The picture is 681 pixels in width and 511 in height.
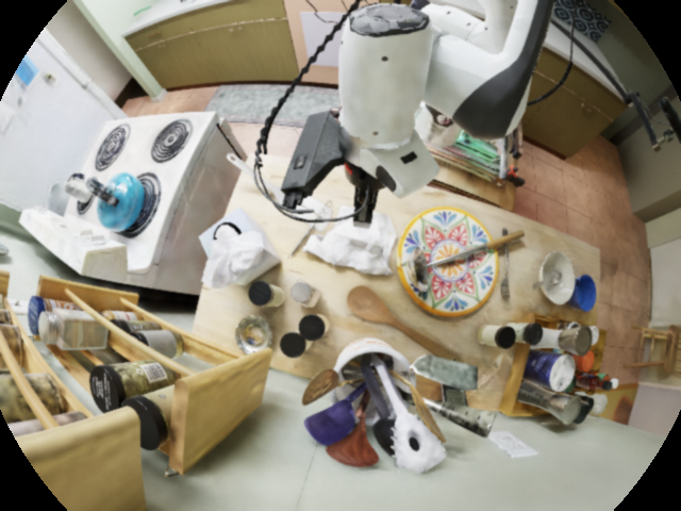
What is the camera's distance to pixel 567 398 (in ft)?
1.059

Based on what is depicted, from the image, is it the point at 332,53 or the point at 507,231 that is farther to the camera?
the point at 332,53

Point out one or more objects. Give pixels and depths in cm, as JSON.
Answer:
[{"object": "patterned colourful plate", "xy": [459, 228], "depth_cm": 59.1}, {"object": "wooden spice shelf", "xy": [223, 405], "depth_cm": 21.7}, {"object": "white crumpled paper towel", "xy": [346, 249], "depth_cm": 57.5}]

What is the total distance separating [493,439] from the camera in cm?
33.2

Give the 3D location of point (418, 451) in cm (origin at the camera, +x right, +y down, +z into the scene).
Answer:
(10.4, 26.2, 26.3)

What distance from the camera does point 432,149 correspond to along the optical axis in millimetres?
667

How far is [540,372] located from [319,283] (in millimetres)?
561

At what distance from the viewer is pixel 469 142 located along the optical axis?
66.7cm

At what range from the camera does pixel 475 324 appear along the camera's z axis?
0.551m

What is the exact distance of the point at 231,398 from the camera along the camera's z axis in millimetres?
235

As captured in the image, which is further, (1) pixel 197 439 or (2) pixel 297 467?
(2) pixel 297 467

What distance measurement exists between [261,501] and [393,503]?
0.132 m

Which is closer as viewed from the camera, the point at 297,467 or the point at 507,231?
the point at 297,467

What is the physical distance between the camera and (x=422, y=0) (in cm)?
40.4

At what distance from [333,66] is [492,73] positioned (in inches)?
73.40

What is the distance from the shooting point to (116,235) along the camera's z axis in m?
0.643

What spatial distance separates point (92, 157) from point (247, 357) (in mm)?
1301

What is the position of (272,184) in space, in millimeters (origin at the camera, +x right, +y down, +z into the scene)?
(-171, -179, 618)
